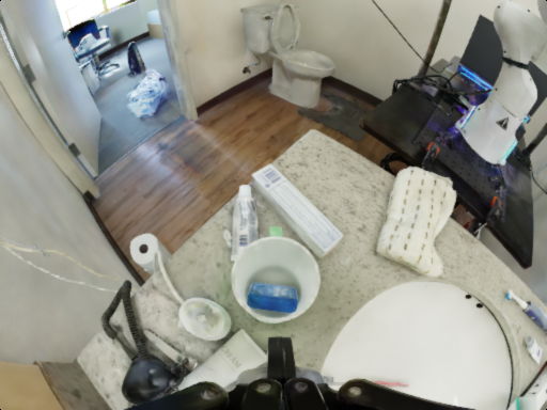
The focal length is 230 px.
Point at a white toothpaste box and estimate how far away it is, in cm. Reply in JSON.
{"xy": [322, 226], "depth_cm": 28.0}
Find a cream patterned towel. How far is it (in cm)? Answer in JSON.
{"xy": [413, 203], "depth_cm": 29.9}
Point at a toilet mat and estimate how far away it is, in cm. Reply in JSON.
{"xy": [337, 116], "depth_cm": 179.1}
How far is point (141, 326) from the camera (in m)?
0.231
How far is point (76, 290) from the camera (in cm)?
37.0
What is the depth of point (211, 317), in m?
0.225
